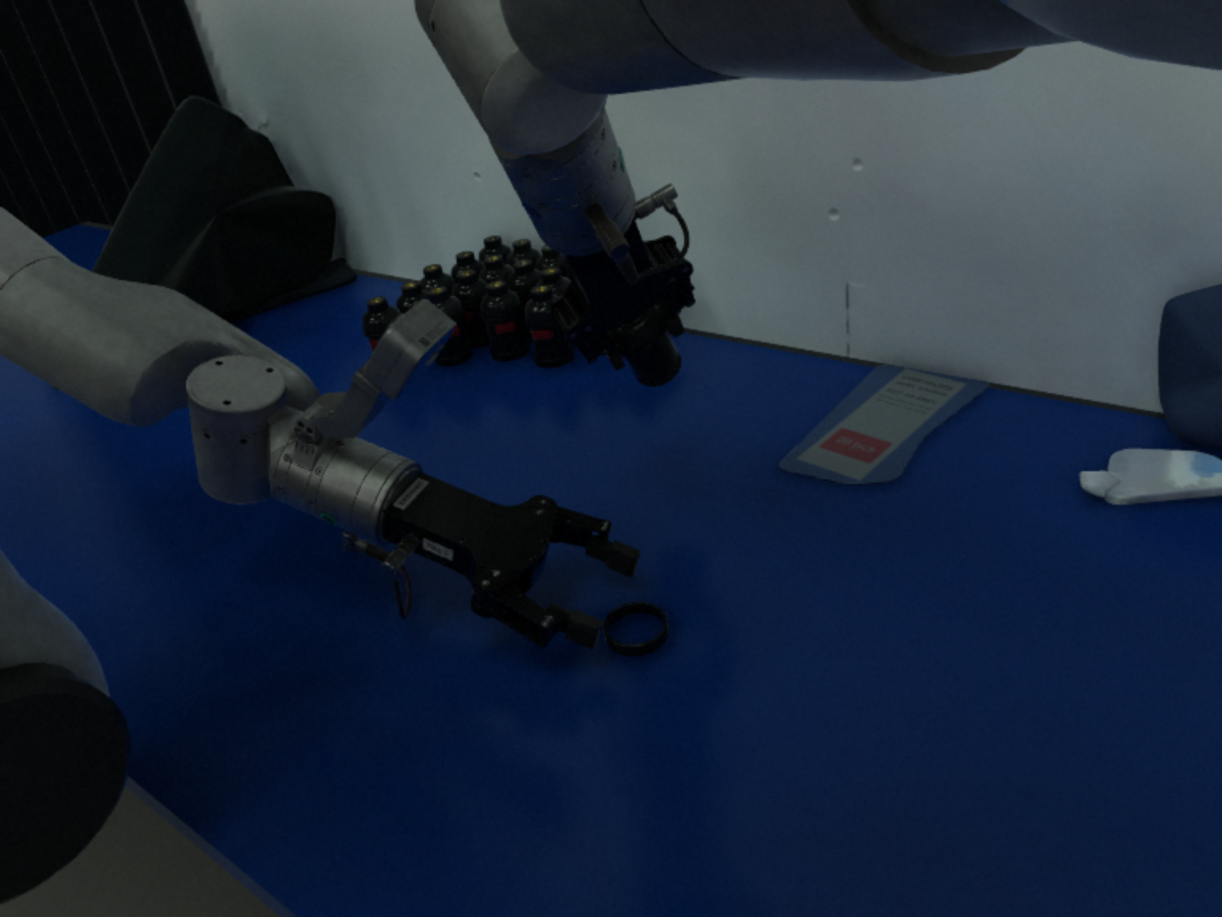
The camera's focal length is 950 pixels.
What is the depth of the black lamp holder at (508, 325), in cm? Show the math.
Real span ≈ 7.6 cm
Opposite edges: (494, 282), (513, 359)
Apparent span = √((513 - 494)² + (359 - 282)²) = 79 px
Depth = focal length × real span / apparent span = 950 × 7.6 / 79 = 91.4 cm
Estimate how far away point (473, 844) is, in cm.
47.5
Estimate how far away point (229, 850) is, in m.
0.492
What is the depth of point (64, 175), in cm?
157.4
